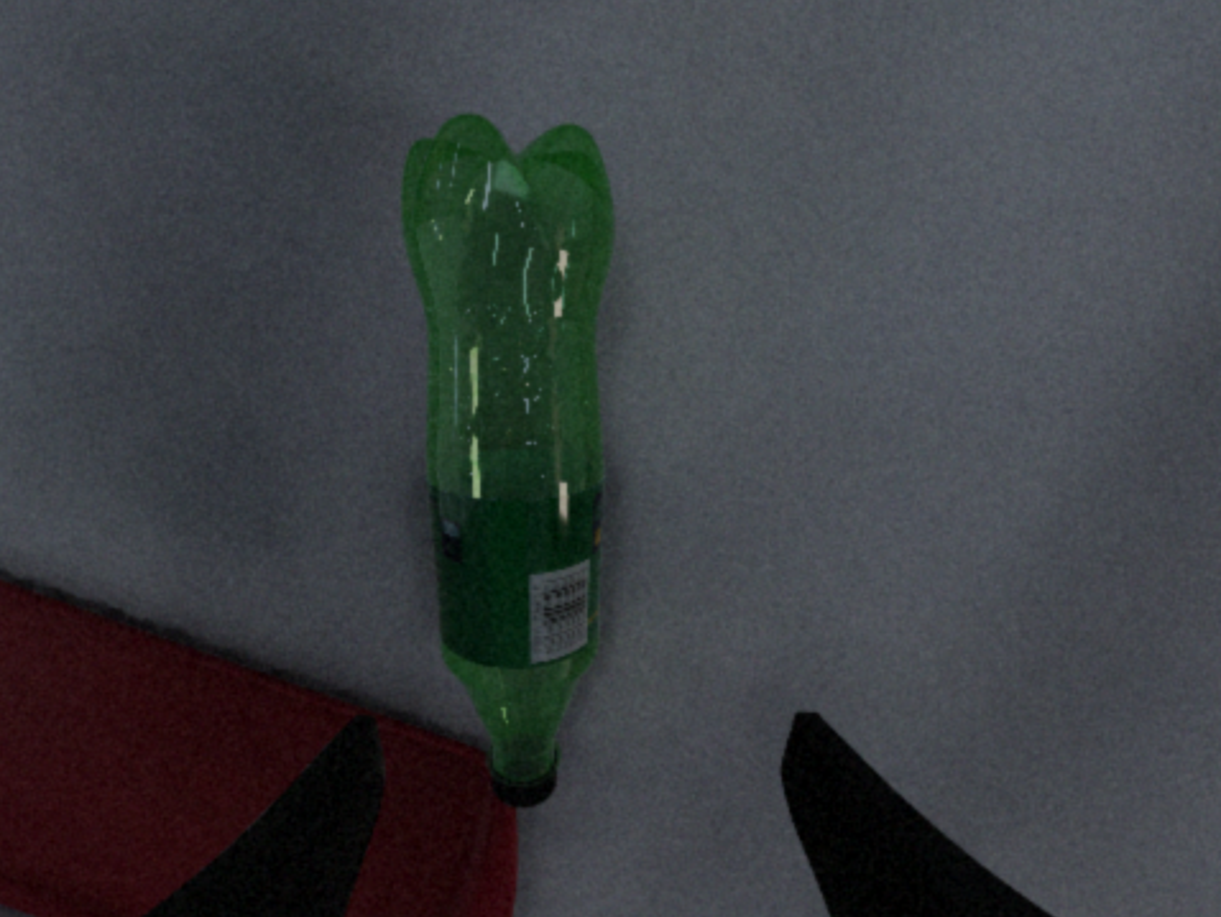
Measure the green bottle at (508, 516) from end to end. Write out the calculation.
Actual size: about 22.0 cm
Edge pixels: (508, 141), (508, 784)
Apparent size = 784 - 141 = 643 px
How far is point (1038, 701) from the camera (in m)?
0.234
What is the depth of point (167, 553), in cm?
26.5
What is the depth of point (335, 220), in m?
0.202
